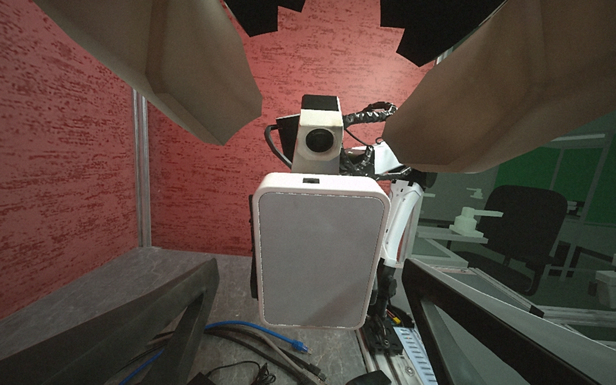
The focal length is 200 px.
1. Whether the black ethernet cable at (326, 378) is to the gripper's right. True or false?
True
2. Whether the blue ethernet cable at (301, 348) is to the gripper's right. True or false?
False
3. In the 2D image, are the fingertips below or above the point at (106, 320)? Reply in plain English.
The fingertips appear above the point at (106, 320) in the 2D image.
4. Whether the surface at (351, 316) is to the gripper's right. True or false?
True
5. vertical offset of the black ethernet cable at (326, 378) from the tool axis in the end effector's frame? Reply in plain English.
The TCP, moving up or down in the gripper's own frame to center on the black ethernet cable at (326, 378), needs to go 34.2cm down.
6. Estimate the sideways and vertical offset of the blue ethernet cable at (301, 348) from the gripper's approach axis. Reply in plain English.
Aligning the claw with the blue ethernet cable at (301, 348) in the gripper frame takes 1.4cm left and 34.5cm down.
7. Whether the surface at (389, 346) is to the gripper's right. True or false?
True
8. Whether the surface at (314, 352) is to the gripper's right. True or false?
True
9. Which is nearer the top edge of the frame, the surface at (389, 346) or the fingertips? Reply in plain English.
The fingertips are closer to the top edge than the surface at (389, 346).
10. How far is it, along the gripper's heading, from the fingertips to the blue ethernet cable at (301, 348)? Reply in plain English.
Depth-wise, along the approach, the blue ethernet cable at (301, 348) lies in front of the fingers by 17.2cm.
